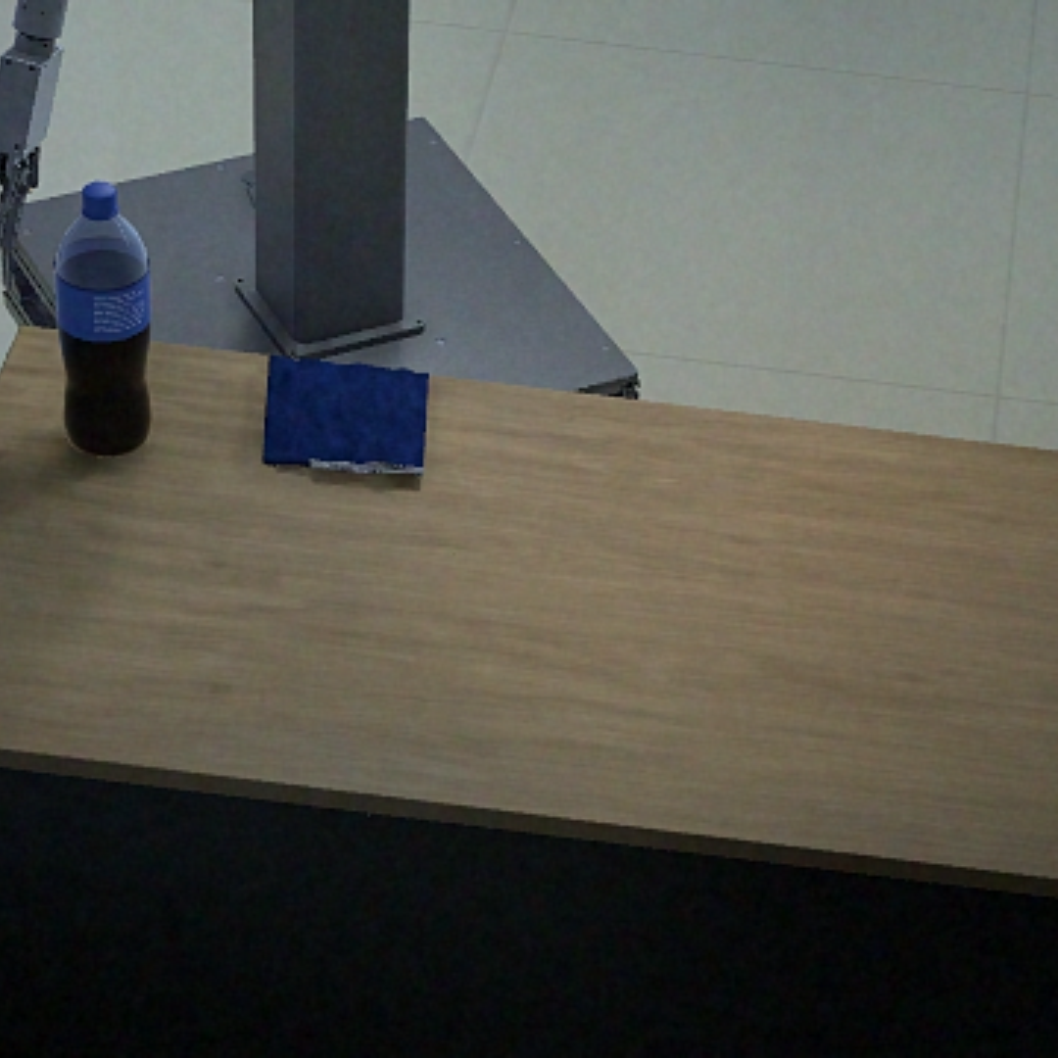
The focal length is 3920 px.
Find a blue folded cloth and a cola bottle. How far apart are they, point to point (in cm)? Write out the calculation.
Blue folded cloth: at (362, 401), depth ≈ 375.6 cm
Cola bottle: at (86, 289), depth ≈ 353.7 cm
Difference across the image ≈ 24.3 cm
Depth difference = 375.6 - 353.7 = 21.9 cm
Total distance = √(difference across the image² + depth difference²) = √(24.3² + 21.9²) = 32.7 cm
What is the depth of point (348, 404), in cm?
375.0
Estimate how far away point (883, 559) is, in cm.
364.3
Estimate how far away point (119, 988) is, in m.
3.520
